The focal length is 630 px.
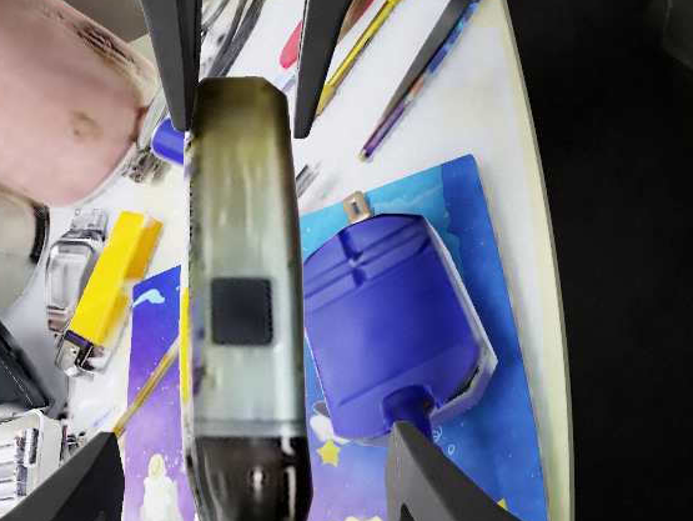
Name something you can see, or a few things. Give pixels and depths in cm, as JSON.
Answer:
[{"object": "pink water bottle", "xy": [58, 104], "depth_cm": 25.9}, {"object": "blue container", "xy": [375, 340], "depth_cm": 18.1}, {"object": "green vape pen", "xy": [234, 206], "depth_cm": 13.6}, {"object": "orange lighter", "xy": [73, 355], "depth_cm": 25.5}]

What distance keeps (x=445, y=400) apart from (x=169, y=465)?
111mm

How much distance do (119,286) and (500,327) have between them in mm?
163

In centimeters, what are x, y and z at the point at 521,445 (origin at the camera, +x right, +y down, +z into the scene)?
(5.0, 5.1, 16.7)

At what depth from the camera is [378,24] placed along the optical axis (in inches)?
10.17

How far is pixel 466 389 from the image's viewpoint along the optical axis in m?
0.16

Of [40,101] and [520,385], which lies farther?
[40,101]

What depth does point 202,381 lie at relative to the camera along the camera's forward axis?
0.12 meters

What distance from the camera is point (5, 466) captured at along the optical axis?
239mm

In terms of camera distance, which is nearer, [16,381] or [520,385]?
[520,385]

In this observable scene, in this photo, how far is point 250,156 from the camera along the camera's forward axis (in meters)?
0.14

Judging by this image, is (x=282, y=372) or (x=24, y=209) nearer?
(x=282, y=372)

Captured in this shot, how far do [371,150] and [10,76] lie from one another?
0.16 m

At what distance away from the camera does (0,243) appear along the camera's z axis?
0.943 feet

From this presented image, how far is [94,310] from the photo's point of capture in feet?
0.85

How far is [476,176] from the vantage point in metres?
0.20

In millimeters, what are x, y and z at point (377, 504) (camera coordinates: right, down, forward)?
(11, 72, 178)

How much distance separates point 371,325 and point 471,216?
49 millimetres
